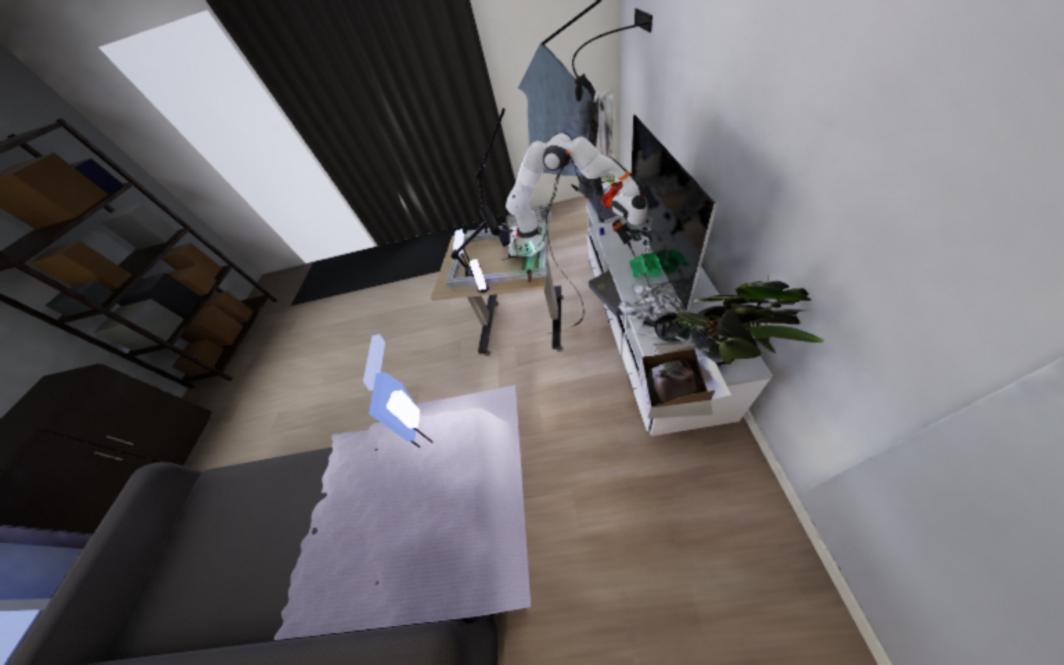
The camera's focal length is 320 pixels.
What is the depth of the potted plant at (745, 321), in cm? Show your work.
Physical size ≈ 25.0 cm
Edge pixels: (737, 287), (754, 357)
Apparent size = sqrt((754 - 737)^2 + (357 - 287)^2) = 72 px
Depth = focal length * physical size / apparent size = 320 * 25.0 / 72 = 111.1 cm
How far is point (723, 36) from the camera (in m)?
1.373
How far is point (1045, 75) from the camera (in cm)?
56.6
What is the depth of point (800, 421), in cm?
139.3
